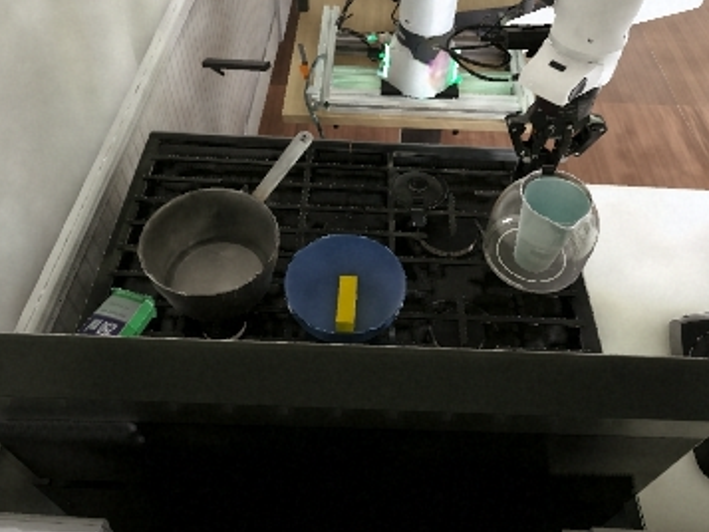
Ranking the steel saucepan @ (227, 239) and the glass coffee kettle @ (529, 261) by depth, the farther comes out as the steel saucepan.
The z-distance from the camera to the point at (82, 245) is 100.3 centimeters.
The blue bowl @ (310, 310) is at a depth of 87.2 centimeters.
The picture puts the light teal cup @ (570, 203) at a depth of 84.2 centimeters.
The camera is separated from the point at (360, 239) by 87.8 centimeters.
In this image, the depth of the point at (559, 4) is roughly 66.8 centimeters.
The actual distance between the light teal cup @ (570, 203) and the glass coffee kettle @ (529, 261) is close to 10.9 centimeters.
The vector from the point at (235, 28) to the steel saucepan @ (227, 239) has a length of 135.0 centimeters.
